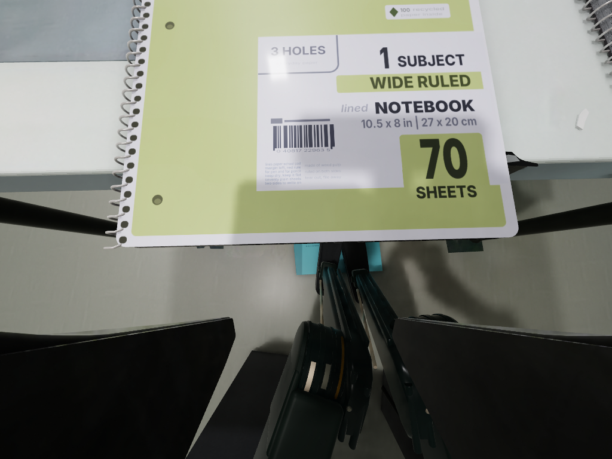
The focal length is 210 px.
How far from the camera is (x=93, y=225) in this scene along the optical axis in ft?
1.428

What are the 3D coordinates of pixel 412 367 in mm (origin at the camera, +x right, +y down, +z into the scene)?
(41, 53, 80)

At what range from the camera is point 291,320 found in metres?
0.807

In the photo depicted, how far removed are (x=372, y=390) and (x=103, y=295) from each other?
1.106m

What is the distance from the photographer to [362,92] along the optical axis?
0.116 m

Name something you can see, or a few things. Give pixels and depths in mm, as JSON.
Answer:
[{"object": "green notebook", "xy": [416, 123], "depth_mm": 113}]

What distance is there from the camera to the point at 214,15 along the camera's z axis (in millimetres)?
124

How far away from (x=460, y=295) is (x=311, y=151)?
0.978 meters

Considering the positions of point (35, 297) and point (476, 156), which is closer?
point (476, 156)

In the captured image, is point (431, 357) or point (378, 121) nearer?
point (431, 357)

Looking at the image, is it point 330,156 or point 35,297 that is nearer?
point 330,156

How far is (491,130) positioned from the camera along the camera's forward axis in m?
0.112

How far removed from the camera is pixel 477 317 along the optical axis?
2.639 ft

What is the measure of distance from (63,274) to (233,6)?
4.001 feet

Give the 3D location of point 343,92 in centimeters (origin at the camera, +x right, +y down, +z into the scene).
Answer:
(2.1, -7.6, 11.6)

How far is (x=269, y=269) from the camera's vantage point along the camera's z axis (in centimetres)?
83.6

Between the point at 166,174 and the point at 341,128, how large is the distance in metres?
0.096

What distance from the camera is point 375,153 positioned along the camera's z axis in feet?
0.362
